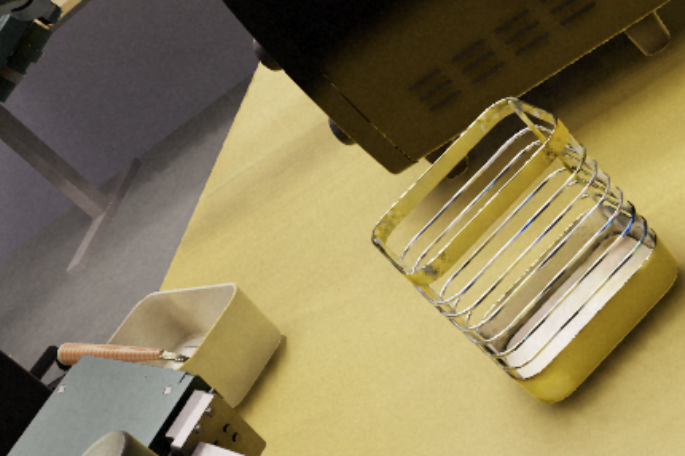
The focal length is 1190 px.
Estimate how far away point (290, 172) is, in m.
1.036
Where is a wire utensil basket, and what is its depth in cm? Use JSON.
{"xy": [561, 286], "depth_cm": 61.4}
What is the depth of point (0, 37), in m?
1.372
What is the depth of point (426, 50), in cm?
73.3
